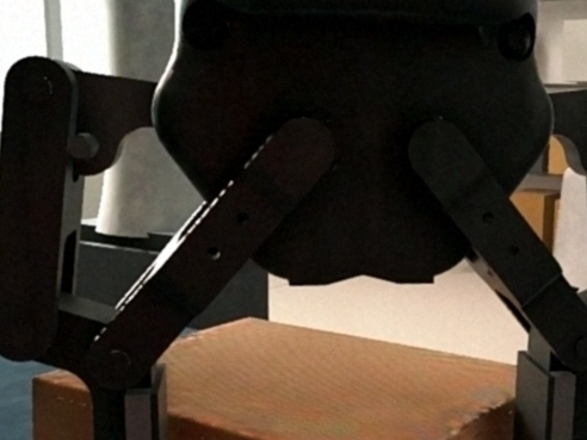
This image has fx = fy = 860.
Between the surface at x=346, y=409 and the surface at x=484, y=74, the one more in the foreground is the surface at x=484, y=74.
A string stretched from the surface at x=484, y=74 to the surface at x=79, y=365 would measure 10 cm.
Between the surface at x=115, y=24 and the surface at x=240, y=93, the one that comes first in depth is the surface at x=240, y=93.
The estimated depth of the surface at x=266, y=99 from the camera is 17 cm.
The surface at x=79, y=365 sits 18 cm from the camera.
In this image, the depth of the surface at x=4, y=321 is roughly 18 cm.
